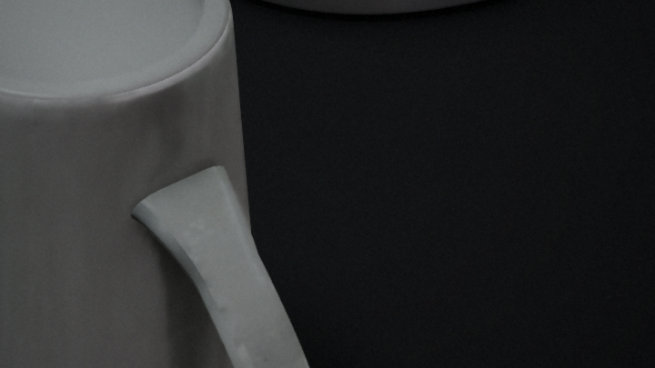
[request] the depth at the spot at 316,255? Round it.
[reply] Around 0.69 m.
[request] distance camera the spot at 138,340
Round it.
[reply] Around 0.55 m.
[request] What's the depth of the spot at 75,245 in this frame? Round it.
[reply] Around 0.53 m.
